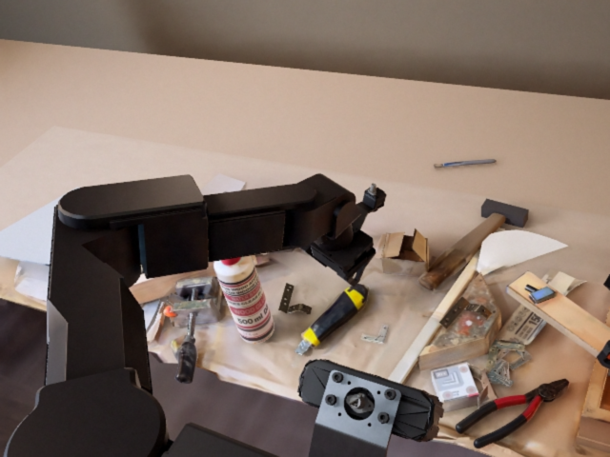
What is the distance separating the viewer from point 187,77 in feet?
6.198

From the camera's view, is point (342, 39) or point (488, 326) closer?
point (488, 326)

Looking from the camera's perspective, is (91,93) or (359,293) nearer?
(359,293)

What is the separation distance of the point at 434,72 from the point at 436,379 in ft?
4.639

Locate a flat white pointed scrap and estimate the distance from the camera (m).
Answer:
[511,248], 1.250 m

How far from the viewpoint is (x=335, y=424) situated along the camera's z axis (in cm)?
46.1

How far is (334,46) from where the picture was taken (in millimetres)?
2367

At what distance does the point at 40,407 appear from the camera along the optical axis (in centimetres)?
56.0

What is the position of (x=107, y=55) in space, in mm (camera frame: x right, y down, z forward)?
(-572, -500, 2057)

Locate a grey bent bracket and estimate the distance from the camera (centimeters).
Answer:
(283,307), 124.2 centimeters

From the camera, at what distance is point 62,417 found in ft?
1.803

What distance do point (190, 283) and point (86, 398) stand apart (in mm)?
708

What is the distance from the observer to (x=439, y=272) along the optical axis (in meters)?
1.226

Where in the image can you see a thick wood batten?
(584, 332)

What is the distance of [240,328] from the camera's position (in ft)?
3.879

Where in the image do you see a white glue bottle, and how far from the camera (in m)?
(233, 282), 1.093 m

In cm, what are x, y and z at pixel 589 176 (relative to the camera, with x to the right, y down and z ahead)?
(54.4, -9.9, 136.0)

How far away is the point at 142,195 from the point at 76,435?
1.217 feet

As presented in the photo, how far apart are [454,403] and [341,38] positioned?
1.567m

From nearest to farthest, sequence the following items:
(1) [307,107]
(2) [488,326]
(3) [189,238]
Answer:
1. (3) [189,238]
2. (2) [488,326]
3. (1) [307,107]

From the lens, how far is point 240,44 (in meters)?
2.550

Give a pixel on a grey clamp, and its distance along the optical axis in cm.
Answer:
(193, 307), 122.6 cm

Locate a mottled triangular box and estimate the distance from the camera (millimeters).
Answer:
(477, 342), 1087 millimeters
